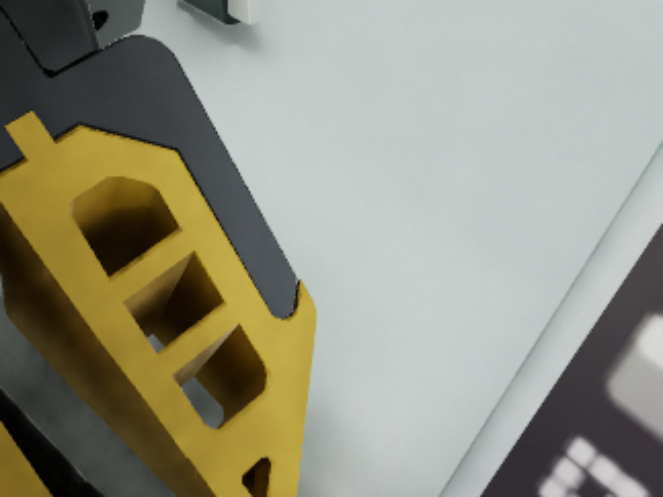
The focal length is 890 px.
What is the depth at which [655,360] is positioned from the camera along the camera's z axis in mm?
80

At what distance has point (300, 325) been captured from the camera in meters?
0.116

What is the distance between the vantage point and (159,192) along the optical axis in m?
0.107

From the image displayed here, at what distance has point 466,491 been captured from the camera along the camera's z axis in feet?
0.316

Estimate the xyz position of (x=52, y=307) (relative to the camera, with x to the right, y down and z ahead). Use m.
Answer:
(-0.035, 0.007, 0.112)

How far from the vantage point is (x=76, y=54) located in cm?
10.2

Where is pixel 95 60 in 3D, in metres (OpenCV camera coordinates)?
(-0.027, -0.021, 0.103)

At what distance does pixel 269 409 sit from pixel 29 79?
4.9 centimetres

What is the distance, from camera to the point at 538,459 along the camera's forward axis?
90 millimetres

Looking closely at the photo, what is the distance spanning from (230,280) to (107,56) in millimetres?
30

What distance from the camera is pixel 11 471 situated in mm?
97

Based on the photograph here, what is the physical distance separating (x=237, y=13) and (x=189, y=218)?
0.338 ft

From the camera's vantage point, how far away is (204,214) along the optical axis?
0.359ft

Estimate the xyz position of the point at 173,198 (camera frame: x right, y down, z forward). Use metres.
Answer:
(-0.019, -0.006, 0.108)

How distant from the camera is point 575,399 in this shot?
0.282ft
